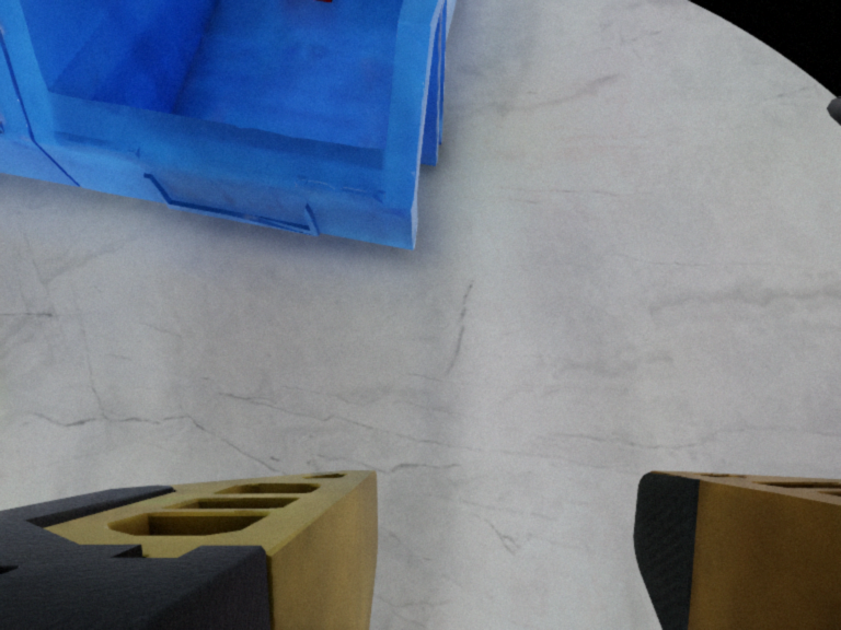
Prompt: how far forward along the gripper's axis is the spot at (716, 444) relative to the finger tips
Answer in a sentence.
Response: The axial distance from the jaws to the spot at (716, 444) is 14.9 cm.

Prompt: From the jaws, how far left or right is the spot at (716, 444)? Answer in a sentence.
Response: The horizontal offset in the image from the tool tip to the spot at (716, 444) is 11.0 cm right.

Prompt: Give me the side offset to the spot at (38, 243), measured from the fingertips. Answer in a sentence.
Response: The lateral shift required before the jaws line up with the spot at (38, 243) is 19.4 cm left.

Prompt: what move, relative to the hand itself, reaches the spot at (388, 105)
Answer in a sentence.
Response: For the jaws to reach the spot at (388, 105), they need to travel 3.0 cm left, 9.4 cm up and 23.4 cm forward.

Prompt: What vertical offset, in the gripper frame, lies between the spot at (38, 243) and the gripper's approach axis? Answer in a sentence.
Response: In the wrist camera image, the vertical offset of the spot at (38, 243) from the gripper's pointing line is 2.7 cm up.

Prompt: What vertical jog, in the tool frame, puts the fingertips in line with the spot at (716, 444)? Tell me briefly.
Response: It's 5.2 cm down.

